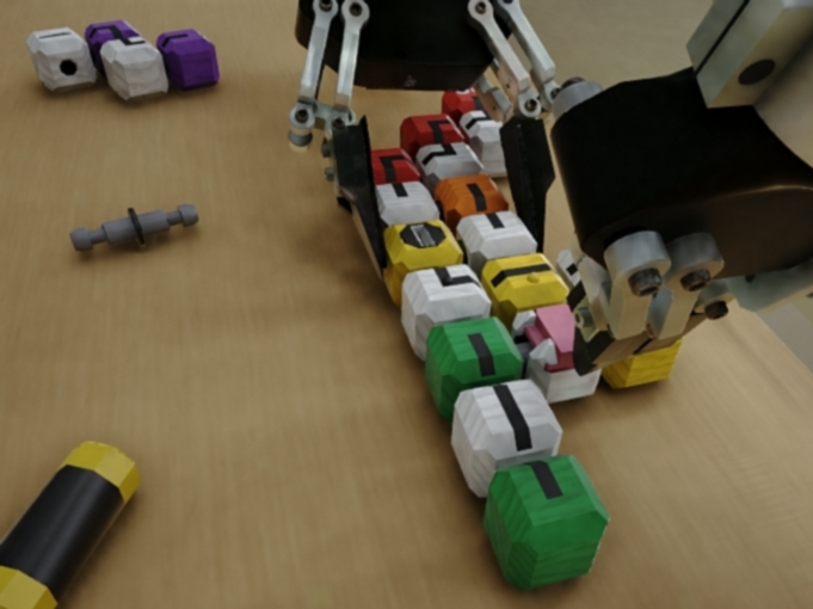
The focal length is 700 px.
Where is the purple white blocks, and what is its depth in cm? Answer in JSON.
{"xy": [57, 56], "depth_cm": 40.3}
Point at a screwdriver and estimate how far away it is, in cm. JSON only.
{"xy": [78, 512], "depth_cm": 19.1}
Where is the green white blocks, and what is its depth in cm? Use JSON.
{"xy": [540, 531], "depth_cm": 18.4}
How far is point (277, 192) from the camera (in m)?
0.35
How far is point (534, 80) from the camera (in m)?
0.30
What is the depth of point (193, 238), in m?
0.32
